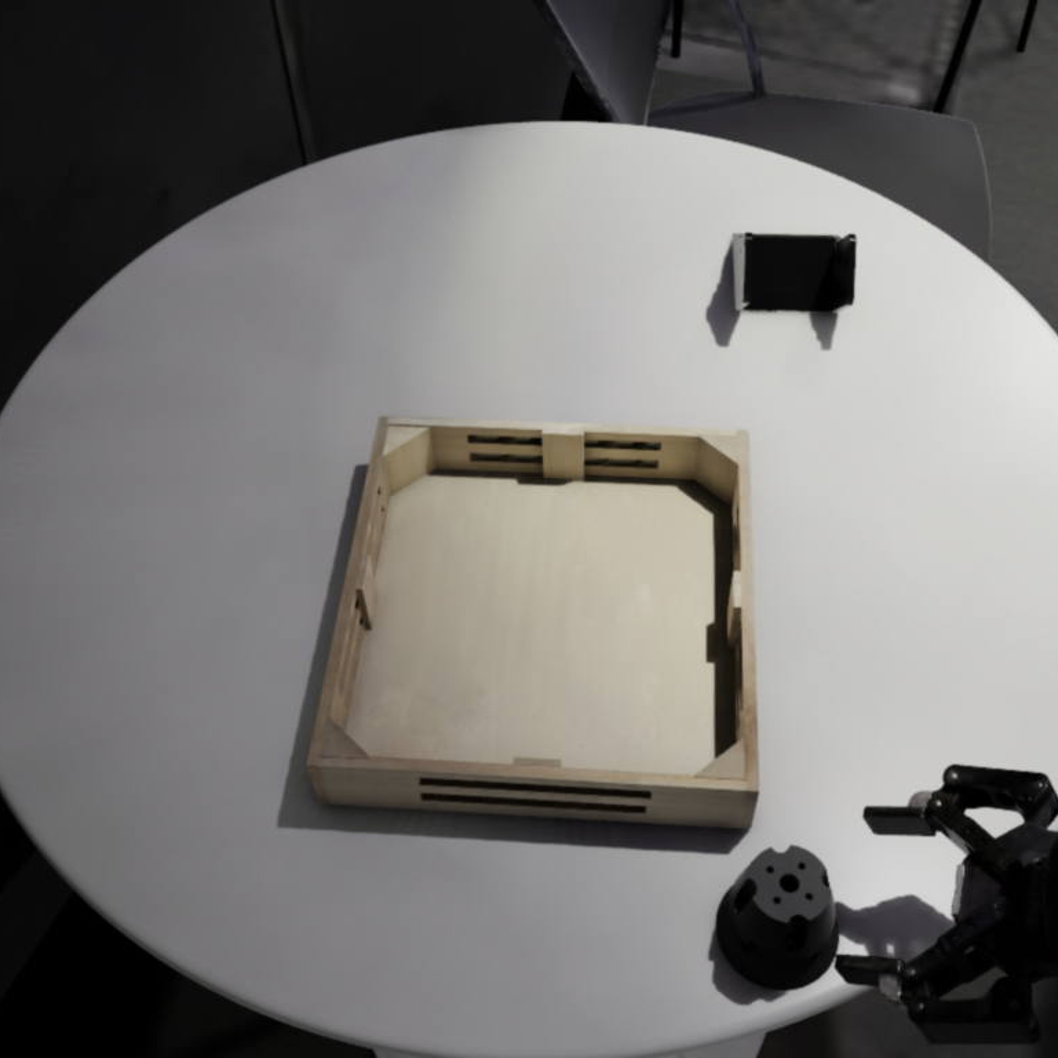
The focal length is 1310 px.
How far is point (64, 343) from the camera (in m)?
1.131
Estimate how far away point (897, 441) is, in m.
1.036
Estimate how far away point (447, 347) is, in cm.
111.5
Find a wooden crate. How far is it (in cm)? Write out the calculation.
Pixel: (478, 584)
Edges: (339, 605), (754, 629)
Size in the image = √((754 - 339)² + (629 - 605)²) = 416 px
Actual size ≈ 28.1 cm
Distance from the camera = focal length · actual size / size in the image = 1310 · 28.1 / 416 = 88.5 cm
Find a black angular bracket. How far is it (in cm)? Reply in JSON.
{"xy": [825, 266], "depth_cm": 112.4}
